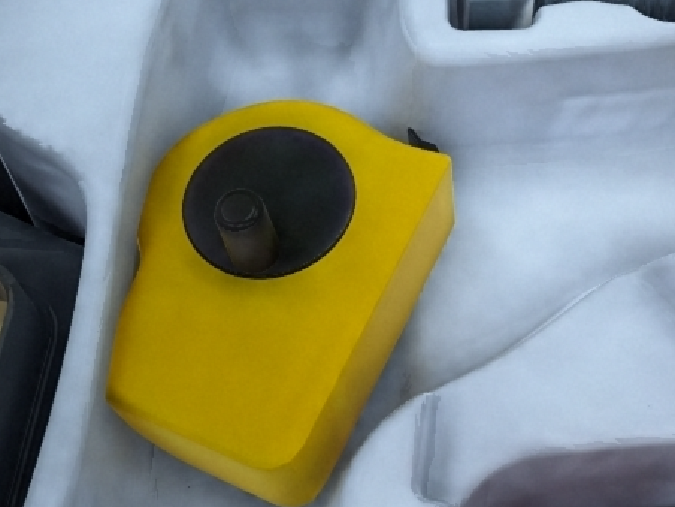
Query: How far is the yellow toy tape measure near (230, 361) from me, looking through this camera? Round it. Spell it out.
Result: Sixteen centimetres
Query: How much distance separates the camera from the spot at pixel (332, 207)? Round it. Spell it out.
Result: Seventeen centimetres
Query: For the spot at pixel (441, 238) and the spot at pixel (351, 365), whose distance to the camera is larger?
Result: The spot at pixel (441, 238)
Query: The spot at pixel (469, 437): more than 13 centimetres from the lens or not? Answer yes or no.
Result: Yes
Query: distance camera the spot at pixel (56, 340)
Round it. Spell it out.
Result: Eighteen centimetres
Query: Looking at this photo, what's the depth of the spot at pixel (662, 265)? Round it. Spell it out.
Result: Seventeen centimetres
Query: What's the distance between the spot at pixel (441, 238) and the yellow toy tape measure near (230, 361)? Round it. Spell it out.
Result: Five centimetres
